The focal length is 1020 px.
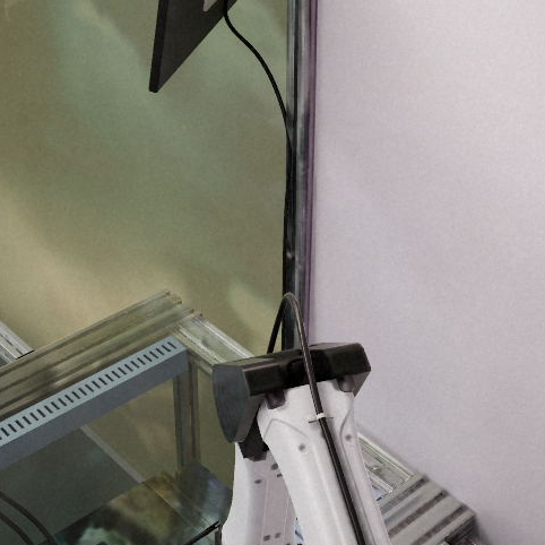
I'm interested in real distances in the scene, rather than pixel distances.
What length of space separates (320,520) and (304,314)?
2.108ft

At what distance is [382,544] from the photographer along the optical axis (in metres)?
0.671

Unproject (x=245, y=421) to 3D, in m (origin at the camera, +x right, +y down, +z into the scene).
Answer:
(-0.020, 0.109, 0.747)

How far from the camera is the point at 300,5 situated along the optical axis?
3.553ft

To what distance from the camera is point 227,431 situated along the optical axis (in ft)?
2.603

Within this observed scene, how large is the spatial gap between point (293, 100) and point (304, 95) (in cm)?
2.3

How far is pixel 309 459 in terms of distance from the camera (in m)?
0.691

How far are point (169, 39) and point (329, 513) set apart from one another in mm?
543

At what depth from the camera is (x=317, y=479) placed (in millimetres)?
685

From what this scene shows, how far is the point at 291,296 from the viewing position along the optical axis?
0.758 m

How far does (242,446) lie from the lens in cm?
79.6

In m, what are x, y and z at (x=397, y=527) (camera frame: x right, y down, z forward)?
(0.146, 0.298, 1.205)

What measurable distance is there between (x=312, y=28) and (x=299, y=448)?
0.548 metres

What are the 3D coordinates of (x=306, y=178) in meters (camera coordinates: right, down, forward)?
(0.041, -0.111, 1.201)

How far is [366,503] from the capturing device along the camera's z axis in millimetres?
683

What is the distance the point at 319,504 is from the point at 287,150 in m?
0.598

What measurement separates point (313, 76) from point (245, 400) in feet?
1.671

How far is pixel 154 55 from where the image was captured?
3.329 ft
